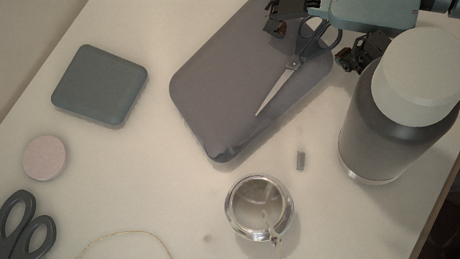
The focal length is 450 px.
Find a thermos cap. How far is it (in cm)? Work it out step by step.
Pixel: (421, 60)
Opposite edges: (415, 28), (415, 126)
Size in pixels = 126 - 28 = 98 px
Actual size ≈ 8.1 cm
Depth = focal length × actual size / size in pixels = 450 × 8.1 / 98 = 37.2 cm
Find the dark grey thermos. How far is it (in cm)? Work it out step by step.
Pixel: (363, 133)
Opposite edges: (348, 106), (426, 151)
Size in pixels = √((426 - 348)² + (151 - 106)²) = 90 px
Actual size ≈ 8.4 cm
Depth = focal length × actual size / size in pixels = 450 × 8.4 / 90 = 42.0 cm
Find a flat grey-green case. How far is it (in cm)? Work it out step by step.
Pixel: (106, 91)
Opposite edges: (64, 72), (134, 100)
Size in pixels = √((134 - 64)² + (100 - 72)²) = 75 px
Actual size ≈ 11.7 cm
Depth = focal length × actual size / size in pixels = 450 × 11.7 / 75 = 70.2 cm
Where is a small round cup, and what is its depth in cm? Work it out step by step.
Pixel: (254, 196)
Opposite edges: (227, 220), (290, 193)
Size in pixels = √((290 - 227)² + (220 - 193)²) = 69 px
Actual size ≈ 8.1 cm
Depth = focal length × actual size / size in pixels = 450 × 8.1 / 69 = 52.8 cm
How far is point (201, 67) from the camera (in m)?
0.609
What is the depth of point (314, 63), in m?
0.591
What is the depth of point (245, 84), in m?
0.592
